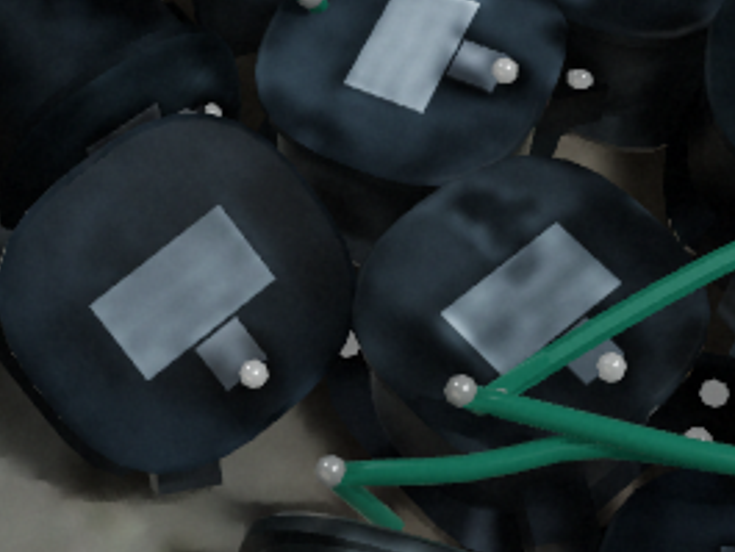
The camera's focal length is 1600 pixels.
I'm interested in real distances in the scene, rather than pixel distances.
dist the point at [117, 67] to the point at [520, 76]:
0.04 meters
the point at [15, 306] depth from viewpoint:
0.15 meters
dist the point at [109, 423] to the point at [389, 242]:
0.03 meters
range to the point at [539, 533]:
0.17 meters
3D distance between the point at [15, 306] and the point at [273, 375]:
0.03 meters
